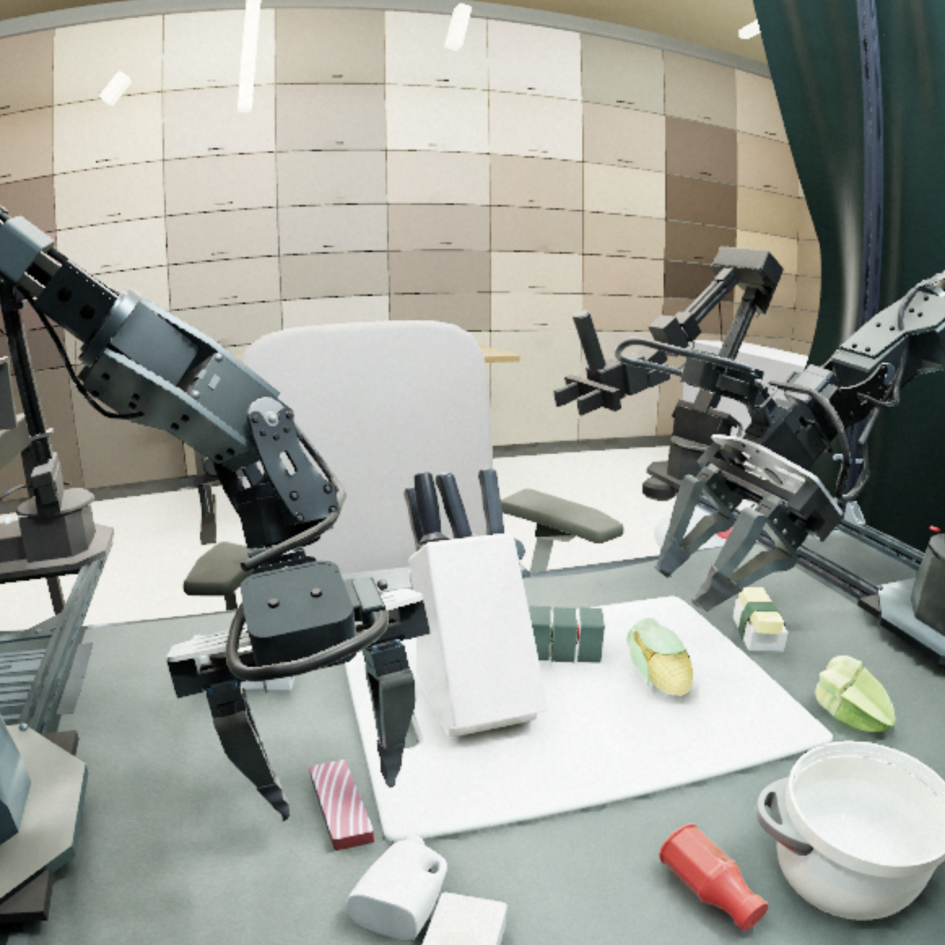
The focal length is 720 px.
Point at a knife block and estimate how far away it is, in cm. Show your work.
Position in the image: (474, 630)
Edge pixels: (453, 540), (489, 728)
Size in pixels = sqrt((489 - 453)^2 + (728 - 540)^2) = 191 px
Physical size: about 13.7 cm
Depth = focal length * physical size / size in pixels = 720 * 13.7 / 191 = 51.6 cm
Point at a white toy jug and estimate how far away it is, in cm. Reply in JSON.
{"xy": [397, 903], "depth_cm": 34.7}
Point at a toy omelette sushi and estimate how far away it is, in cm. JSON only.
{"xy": [755, 604], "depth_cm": 64.3}
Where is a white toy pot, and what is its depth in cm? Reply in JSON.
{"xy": [903, 814], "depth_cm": 38.6}
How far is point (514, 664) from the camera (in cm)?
51.2
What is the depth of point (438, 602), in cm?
50.7
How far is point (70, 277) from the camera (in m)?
0.307
